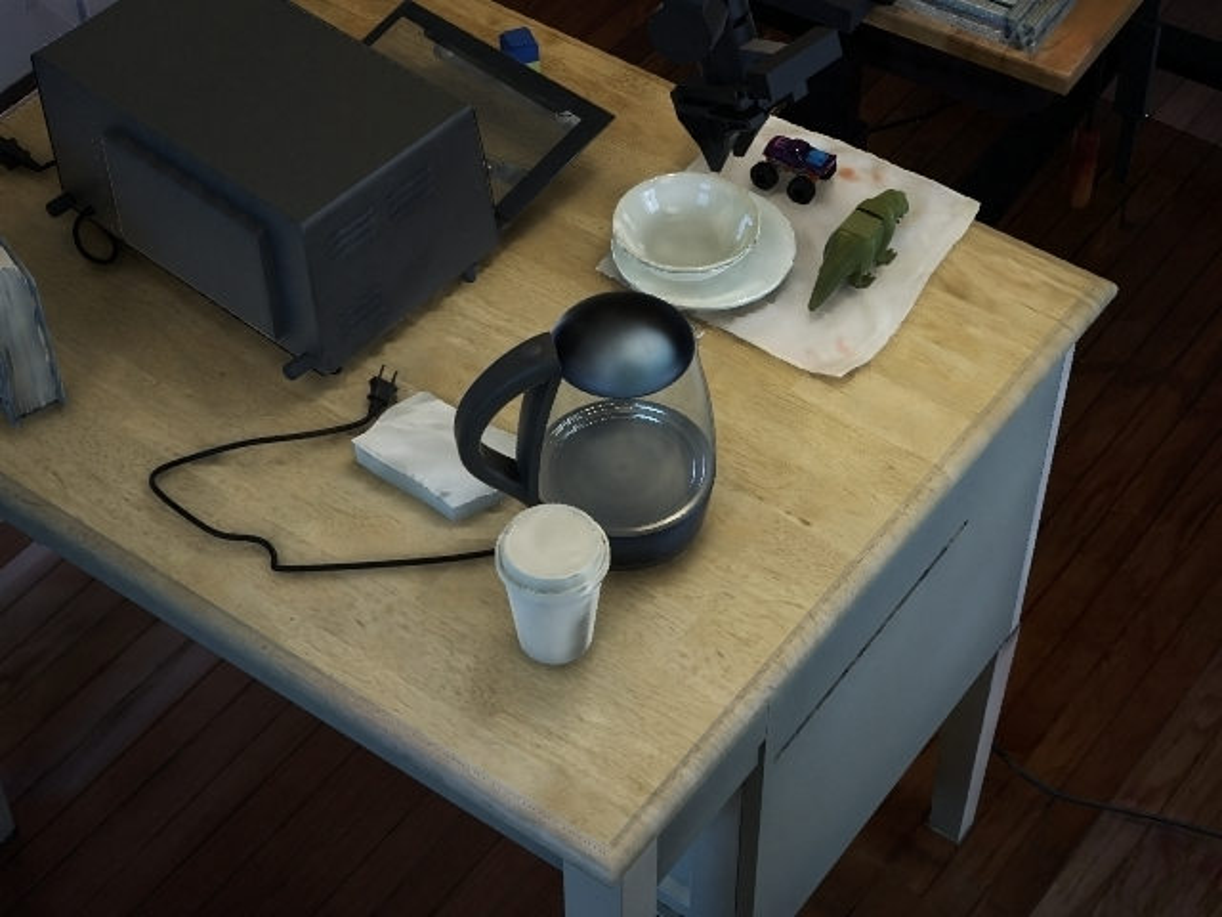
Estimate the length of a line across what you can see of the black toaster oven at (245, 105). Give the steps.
True span ≈ 41.2 cm
Edge pixels: (103, 8), (477, 264)
Span in pixels = √((477 − 103)² + (264 − 8)²) = 453 px
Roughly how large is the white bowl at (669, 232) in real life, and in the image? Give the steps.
True span ≈ 13.5 cm
Edge pixels: (613, 221), (759, 221)
Span in pixels = 759 − 613 = 146 px
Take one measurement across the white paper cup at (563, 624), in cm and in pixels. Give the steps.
True span ≈ 6.2 cm
Edge pixels: (515, 626), (593, 623)
Span in pixels = √((593 − 515)² + (626 − 623)²) = 78 px
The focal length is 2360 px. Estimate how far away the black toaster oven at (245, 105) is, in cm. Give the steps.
Distance from the camera = focal length × true span ÷ span in pixels = 2360 × 41.2 ÷ 453 = 214.6 cm
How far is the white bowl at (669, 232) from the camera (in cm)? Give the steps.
Distance from the camera = focal length × true span ÷ span in pixels = 2360 × 13.5 ÷ 146 = 218.2 cm
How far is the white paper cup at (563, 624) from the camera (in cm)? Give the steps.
Distance from the camera = focal length × true span ÷ span in pixels = 2360 × 6.2 ÷ 78 = 187.6 cm
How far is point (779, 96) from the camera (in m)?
2.099
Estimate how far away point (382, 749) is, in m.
1.975
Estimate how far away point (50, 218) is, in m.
2.277
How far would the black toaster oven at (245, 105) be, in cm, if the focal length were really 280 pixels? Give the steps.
Distance from the camera = focal length × true span ÷ span in pixels = 280 × 41.2 ÷ 453 = 25.5 cm
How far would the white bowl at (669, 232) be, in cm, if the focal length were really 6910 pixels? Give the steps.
Distance from the camera = focal length × true span ÷ span in pixels = 6910 × 13.5 ÷ 146 = 638.9 cm
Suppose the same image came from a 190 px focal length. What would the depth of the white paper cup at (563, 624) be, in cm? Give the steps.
Distance from the camera = focal length × true span ÷ span in pixels = 190 × 6.2 ÷ 78 = 15.1 cm
